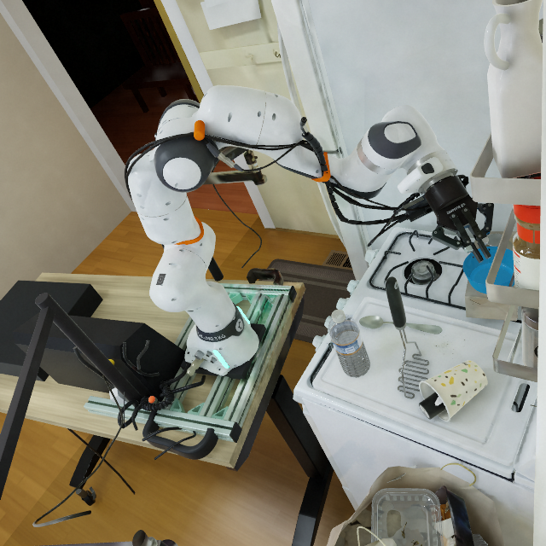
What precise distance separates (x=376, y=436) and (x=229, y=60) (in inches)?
77.90

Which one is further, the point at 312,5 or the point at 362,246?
the point at 362,246

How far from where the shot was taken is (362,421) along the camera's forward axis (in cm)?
116.1

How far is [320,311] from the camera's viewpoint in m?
2.652

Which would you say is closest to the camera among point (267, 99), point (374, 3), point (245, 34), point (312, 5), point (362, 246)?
point (267, 99)

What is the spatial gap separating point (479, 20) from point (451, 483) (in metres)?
0.976

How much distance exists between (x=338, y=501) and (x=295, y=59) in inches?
61.71

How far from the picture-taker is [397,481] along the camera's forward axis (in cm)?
115.6

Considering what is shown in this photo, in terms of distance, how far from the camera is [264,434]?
2257 mm

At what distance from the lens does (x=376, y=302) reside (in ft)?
4.248

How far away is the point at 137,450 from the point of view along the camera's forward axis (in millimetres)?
2428

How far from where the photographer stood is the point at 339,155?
4.943 ft

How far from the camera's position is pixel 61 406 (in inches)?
61.77

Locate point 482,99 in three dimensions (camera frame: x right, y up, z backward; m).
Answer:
(0.476, 0.394, -1.155)

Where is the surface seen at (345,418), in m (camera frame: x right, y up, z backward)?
(0.170, -0.340, -1.189)

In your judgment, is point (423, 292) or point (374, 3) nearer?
point (374, 3)

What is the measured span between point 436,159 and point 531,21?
673 mm
